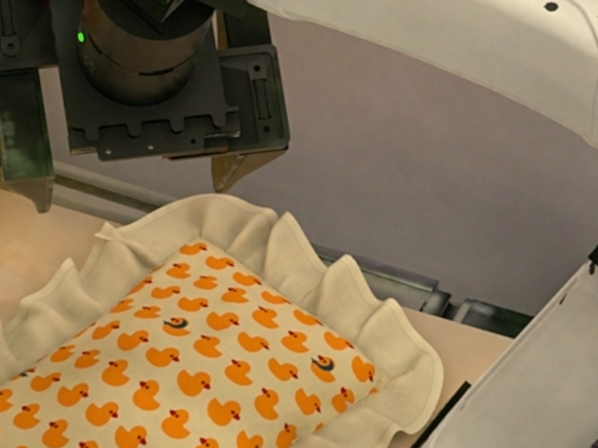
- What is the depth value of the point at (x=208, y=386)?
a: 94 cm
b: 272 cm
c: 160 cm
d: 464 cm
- c
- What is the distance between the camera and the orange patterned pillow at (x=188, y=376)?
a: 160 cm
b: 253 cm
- a
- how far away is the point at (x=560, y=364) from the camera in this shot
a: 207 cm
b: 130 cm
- b
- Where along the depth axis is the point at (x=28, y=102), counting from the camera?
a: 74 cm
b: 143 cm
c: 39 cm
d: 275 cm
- b
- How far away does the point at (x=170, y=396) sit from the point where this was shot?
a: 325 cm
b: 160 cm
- b
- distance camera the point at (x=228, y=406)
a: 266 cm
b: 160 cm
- b
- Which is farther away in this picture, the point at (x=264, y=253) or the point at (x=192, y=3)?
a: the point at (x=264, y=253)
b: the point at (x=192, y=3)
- a
